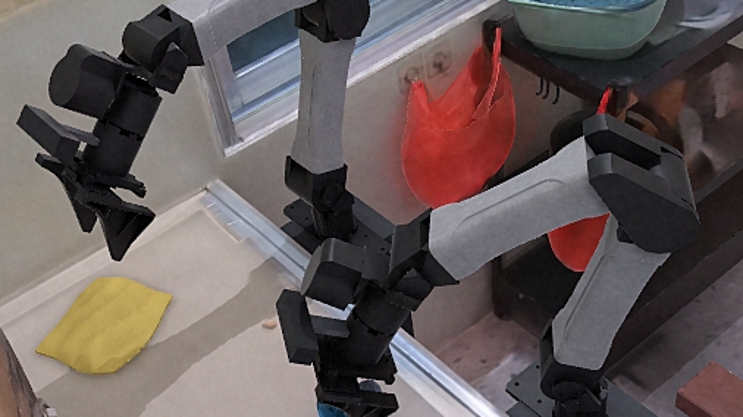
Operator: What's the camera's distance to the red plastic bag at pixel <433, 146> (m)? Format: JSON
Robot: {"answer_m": 1.8}
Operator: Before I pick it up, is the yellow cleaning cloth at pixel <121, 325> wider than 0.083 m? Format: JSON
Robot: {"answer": true}
